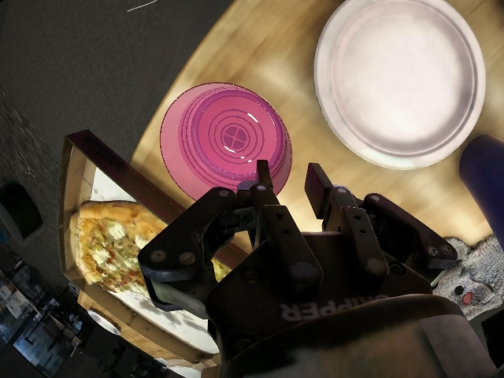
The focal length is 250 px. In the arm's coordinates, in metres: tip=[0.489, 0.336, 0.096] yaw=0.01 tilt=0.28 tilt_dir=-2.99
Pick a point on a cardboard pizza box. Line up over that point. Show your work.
Cardboard pizza box: at (85, 146)
Going straight down, the gripper lands at: (290, 157)
Gap right in the picture ≈ -0.243 m
Gap up in the picture ≈ -0.024 m (measured in the arm's xy plane; from this camera angle, the point appears above the landing spot)
Picture right, in the arm's axes = (cos(yaw), sin(yaw)) = (cos(0.01), sin(0.01)) = (1.000, 0.010)
Picture up, in the arm's axes = (-sin(yaw), cos(yaw)) = (-0.010, 1.000)
Move = gap right × picture right + gap up × picture up = -0.243 × (1.000, 0.010) + (-0.024) × (-0.010, 1.000) = (-0.243, -0.026) m
Goal = tip + move = (0.489, 0.336) + (-0.243, -0.026) = (0.246, 0.310) m
Distance to move = √((-0.243)² + (-0.026)²) = 0.244 m
Lined up already (within 0.02 m)? 0.244 ≥ 0.02, so no
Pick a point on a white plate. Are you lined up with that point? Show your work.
White plate: at (374, 51)
Going straight down, the gripper lands at: (290, 157)
Gap right in the picture ≈ 0.055 m
Gap up in the picture ≈ 0.093 m
Picture right, in the arm's axes = (cos(yaw), sin(yaw)) = (cos(0.01), sin(0.01)) = (1.000, 0.010)
Picture up, in the arm's axes = (-sin(yaw), cos(yaw)) = (-0.010, 1.000)
Move = gap right × picture right + gap up × picture up = 0.055 × (1.000, 0.010) + 0.093 × (-0.010, 1.000) = (0.054, 0.094) m
Goal = tip + move = (0.489, 0.336) + (0.054, 0.094) = (0.543, 0.430) m
Distance to move = √(0.054² + 0.094²) = 0.108 m
Lined up (within 0.02 m)? 0.108 ≥ 0.02, so no
